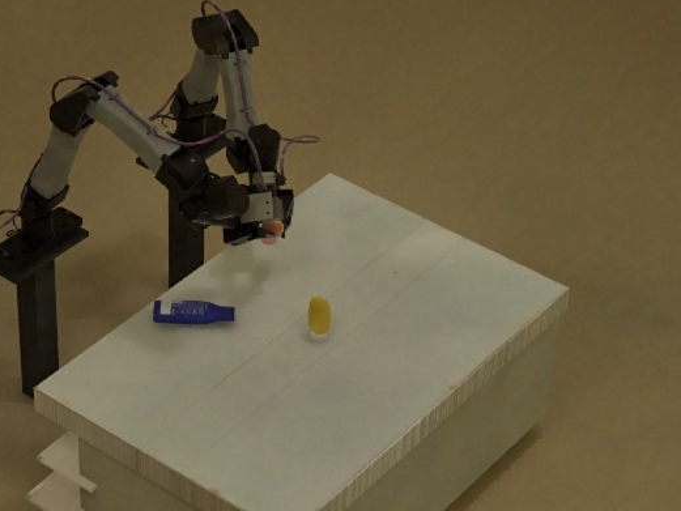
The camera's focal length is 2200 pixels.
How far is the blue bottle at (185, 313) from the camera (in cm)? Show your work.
Real size ≈ 15.7 cm
Edges: (152, 313), (235, 313)
Size in pixels = 235 - 152 = 83 px
Distance = focal length × real size / size in pixels = 2200 × 15.7 / 83 = 416.1 cm
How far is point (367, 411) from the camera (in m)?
4.025
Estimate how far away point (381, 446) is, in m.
3.949
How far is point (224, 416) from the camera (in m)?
4.004
